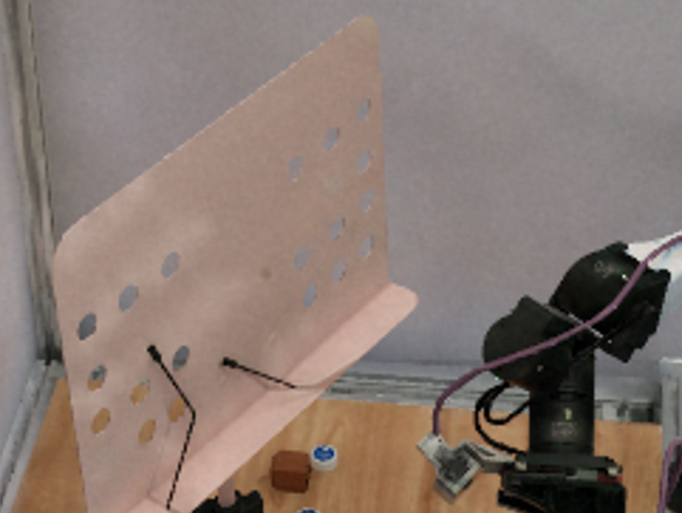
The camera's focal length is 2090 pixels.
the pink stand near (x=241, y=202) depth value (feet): 5.5
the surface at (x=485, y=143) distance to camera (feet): 7.6
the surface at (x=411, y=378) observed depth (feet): 8.2
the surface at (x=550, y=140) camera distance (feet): 7.6
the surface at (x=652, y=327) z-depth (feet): 5.9
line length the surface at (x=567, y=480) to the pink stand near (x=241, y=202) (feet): 1.2
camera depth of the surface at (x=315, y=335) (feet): 6.1
